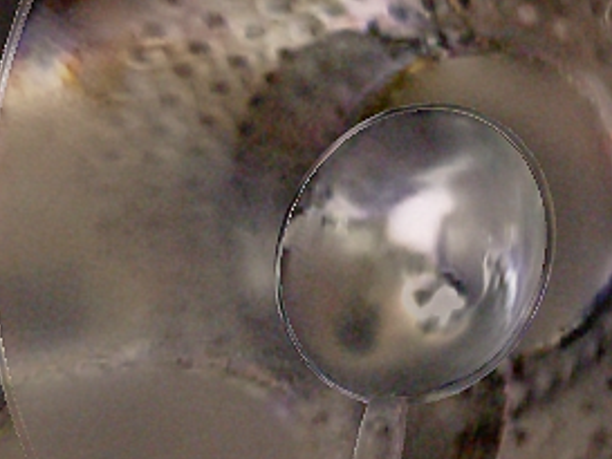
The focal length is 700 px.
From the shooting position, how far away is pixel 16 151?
0.918ft

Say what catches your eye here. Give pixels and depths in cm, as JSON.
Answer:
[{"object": "steel ladle", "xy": [420, 303], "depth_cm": 29.4}]

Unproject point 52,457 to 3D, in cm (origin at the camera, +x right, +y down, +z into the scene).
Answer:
(-9.3, 8.5, 26.6)

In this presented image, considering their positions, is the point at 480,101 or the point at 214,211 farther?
the point at 214,211

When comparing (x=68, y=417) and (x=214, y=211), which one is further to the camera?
(x=214, y=211)

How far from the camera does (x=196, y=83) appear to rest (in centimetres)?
29.6

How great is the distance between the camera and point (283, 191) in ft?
1.04

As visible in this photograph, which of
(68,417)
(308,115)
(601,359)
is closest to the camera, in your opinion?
(601,359)

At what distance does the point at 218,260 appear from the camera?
0.31 meters

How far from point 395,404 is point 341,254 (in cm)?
8.3

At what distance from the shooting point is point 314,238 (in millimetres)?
307

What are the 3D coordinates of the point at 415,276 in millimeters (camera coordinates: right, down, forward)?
(48, 20, 300)

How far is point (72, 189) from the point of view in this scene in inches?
11.47

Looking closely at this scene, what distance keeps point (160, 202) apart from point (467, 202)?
0.13m

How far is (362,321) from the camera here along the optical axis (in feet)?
0.97

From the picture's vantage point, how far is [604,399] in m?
0.23

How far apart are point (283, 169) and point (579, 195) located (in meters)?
0.13

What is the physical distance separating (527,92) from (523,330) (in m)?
0.09
